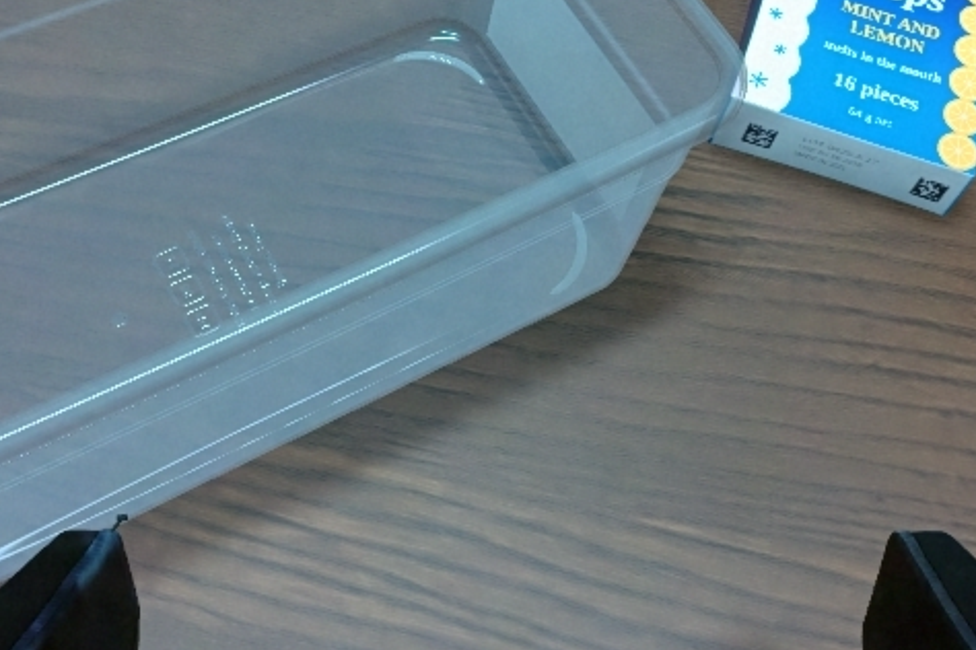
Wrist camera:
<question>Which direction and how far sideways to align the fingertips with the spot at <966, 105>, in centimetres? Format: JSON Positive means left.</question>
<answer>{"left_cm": -15.4}</answer>
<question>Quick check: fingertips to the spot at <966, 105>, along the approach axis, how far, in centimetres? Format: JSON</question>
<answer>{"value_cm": 30.0}</answer>
